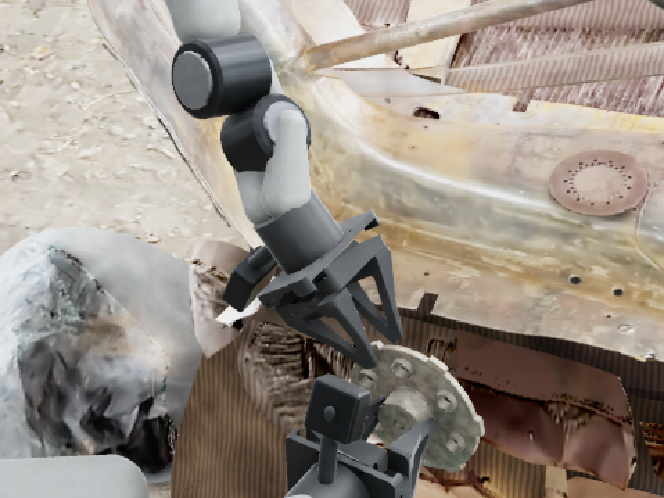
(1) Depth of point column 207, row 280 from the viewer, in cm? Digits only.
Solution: 243
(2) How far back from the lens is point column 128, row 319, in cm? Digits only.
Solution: 272
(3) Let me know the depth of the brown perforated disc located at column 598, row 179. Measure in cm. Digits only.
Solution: 230
